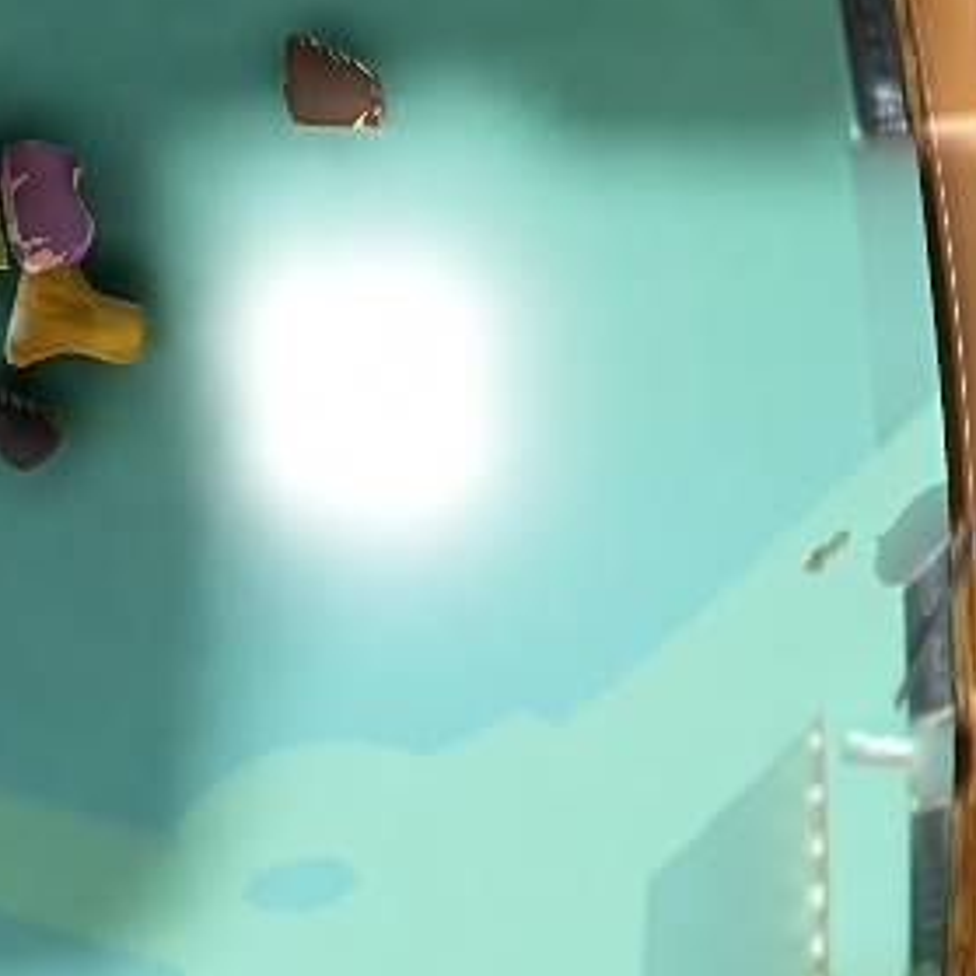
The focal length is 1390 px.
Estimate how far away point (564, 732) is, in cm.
20.6
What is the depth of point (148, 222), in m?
0.201
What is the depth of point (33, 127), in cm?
20.1
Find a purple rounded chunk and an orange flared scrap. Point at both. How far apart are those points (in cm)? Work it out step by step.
Purple rounded chunk: pixel (40, 215), depth ≈ 19.1 cm
Orange flared scrap: pixel (57, 309), depth ≈ 19.3 cm
Offset across the image ≈ 1.3 cm
Depth offset = 19.3 - 19.1 = 0.2 cm
Straight-line distance = √(offset across the image² + depth offset²) = √(1.3² + 0.2²) = 1.3 cm
